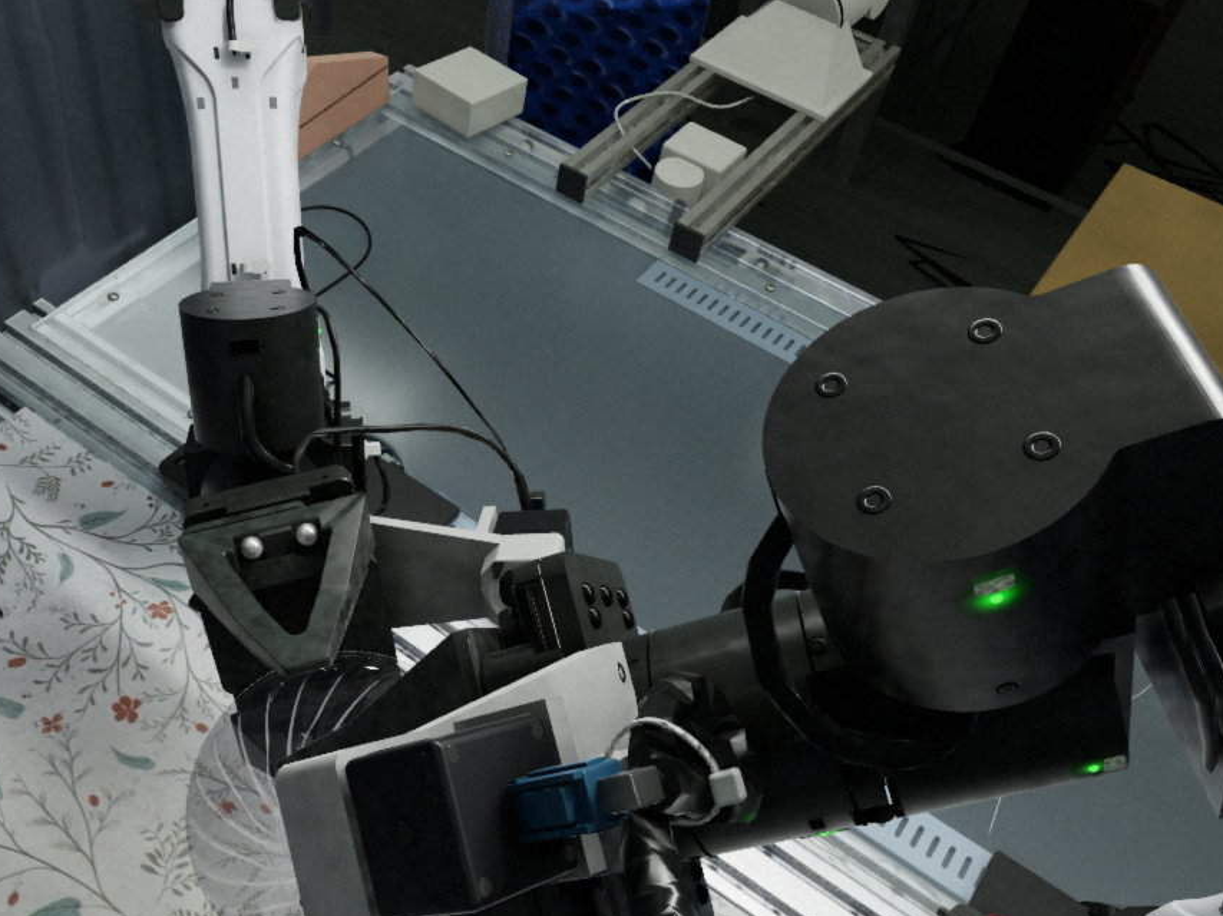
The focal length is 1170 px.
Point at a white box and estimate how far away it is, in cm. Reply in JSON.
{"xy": [446, 83], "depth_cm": 113.9}
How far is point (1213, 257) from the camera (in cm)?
130.9
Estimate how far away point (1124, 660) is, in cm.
23.2
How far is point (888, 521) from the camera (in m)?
0.19
